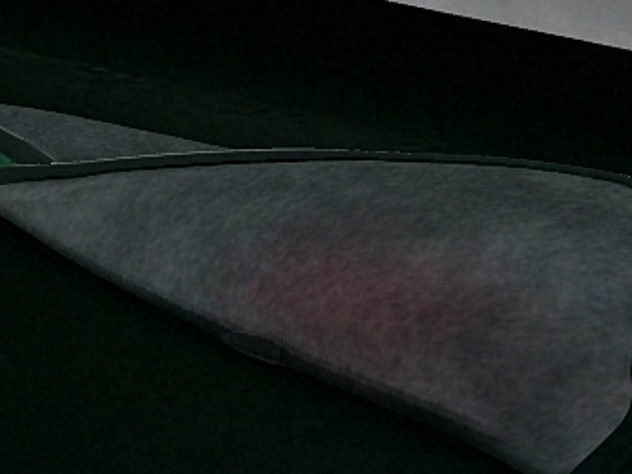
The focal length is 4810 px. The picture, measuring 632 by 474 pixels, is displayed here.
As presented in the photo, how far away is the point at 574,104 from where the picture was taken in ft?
4.477

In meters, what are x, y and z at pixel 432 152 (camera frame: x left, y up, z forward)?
(-0.033, 0.024, 1.342)

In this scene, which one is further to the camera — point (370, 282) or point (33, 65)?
point (33, 65)

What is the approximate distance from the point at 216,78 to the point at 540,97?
95mm

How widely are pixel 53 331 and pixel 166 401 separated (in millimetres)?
49

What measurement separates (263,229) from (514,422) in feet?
0.346

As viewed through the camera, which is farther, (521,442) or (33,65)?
(33,65)

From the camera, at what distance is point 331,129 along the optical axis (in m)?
1.357

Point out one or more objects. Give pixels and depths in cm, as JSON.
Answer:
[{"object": "dark grey folded cloth", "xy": [470, 310], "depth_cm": 120.6}]

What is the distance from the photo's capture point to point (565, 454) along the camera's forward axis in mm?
1172

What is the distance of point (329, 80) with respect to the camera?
138.5cm

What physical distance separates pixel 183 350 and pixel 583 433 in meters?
0.128

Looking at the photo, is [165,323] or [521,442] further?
[165,323]

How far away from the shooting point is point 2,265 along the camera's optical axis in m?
1.295

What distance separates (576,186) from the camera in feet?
4.133

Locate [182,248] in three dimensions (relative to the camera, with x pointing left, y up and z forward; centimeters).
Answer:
(3.5, -0.3, 126.1)

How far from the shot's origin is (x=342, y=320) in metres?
1.221

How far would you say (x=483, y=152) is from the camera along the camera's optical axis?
134.1 cm
